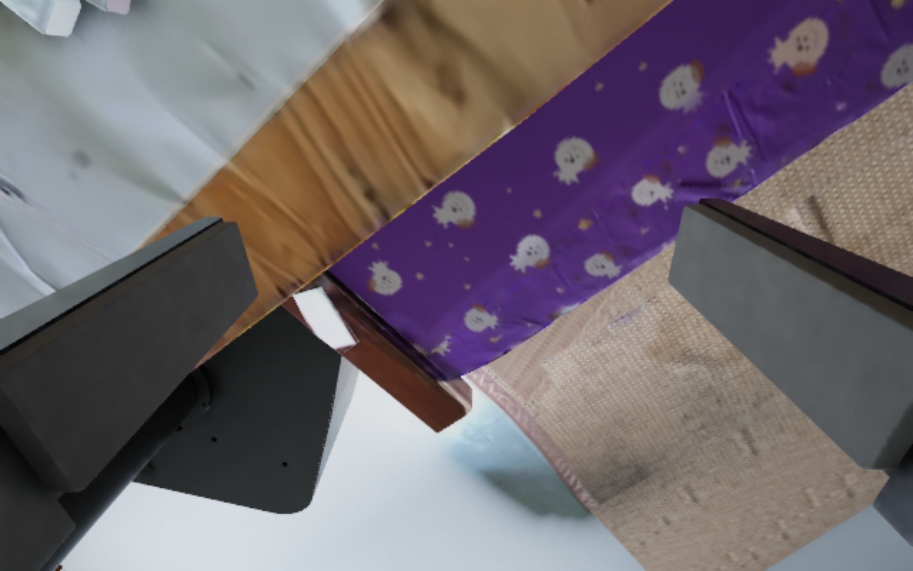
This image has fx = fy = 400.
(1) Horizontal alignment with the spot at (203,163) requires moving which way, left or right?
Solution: Left.
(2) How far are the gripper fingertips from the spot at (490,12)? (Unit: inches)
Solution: ~3.1 in.
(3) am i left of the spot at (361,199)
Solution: No.
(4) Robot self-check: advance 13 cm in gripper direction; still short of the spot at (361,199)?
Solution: No.
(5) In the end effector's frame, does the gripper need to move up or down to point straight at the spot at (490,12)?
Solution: Up.
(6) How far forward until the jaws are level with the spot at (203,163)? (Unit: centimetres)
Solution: ~6.4 cm.
